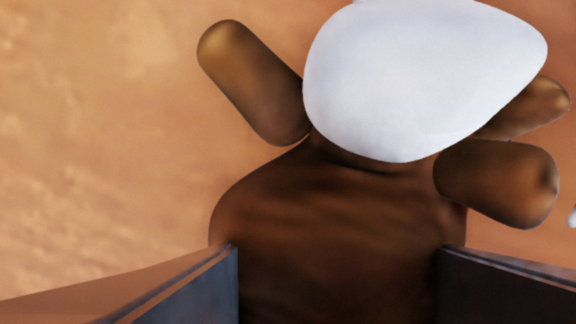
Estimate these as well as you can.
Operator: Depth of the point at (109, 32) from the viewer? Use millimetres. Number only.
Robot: 127
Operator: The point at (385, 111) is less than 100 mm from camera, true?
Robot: Yes
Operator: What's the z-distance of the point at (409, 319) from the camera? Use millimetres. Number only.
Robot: 90
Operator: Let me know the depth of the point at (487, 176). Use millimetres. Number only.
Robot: 84
